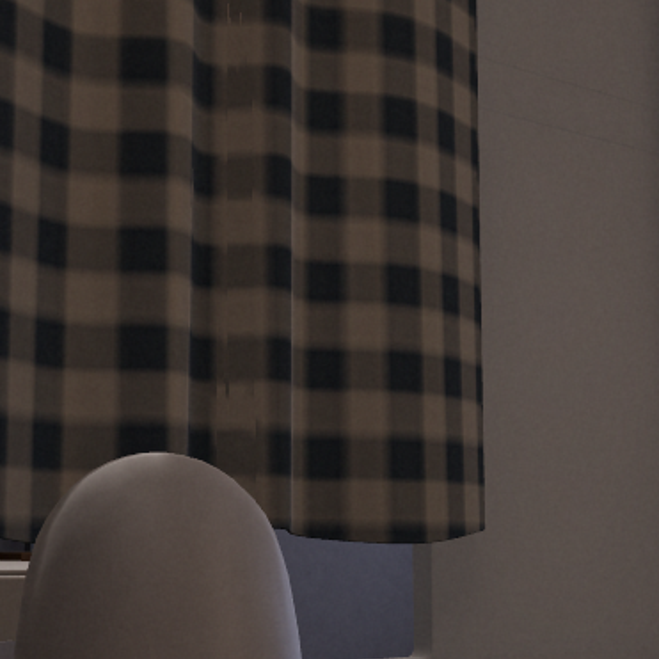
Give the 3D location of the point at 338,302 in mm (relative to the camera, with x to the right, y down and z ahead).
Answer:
(2, -5, 303)

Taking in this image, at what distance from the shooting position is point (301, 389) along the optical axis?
0.976ft

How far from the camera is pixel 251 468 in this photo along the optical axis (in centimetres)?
27.9

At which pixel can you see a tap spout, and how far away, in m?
[146,551], 0.130 m

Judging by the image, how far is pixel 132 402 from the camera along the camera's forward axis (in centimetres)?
26.3

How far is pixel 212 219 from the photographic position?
28.6 centimetres

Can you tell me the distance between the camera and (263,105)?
290mm

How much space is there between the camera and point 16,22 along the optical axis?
0.255m

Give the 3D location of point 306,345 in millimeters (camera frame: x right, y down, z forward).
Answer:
(-5, 3, 300)

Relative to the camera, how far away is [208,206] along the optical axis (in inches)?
11.28

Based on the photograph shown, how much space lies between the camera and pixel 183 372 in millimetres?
269
